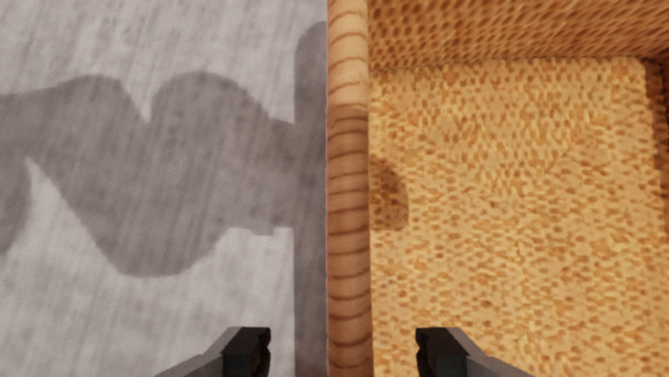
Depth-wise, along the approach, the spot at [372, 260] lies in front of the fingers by 9.5 cm.
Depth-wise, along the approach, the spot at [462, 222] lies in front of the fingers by 9.3 cm.
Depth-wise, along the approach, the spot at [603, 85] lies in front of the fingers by 9.2 cm.
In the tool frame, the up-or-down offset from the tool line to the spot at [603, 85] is 15.4 cm up.
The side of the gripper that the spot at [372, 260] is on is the right.
